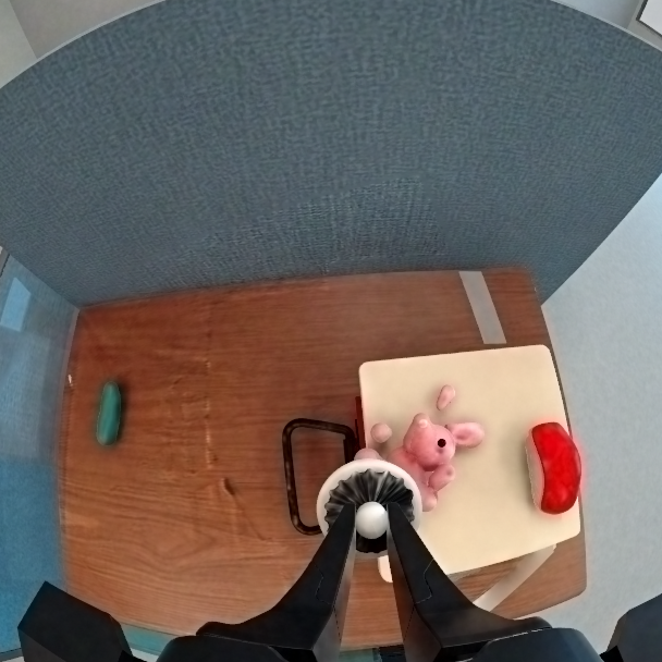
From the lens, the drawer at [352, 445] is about 10.3 inches away.
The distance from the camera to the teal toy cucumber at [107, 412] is 12.2 inches.
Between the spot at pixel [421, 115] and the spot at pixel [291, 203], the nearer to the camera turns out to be the spot at pixel [421, 115].
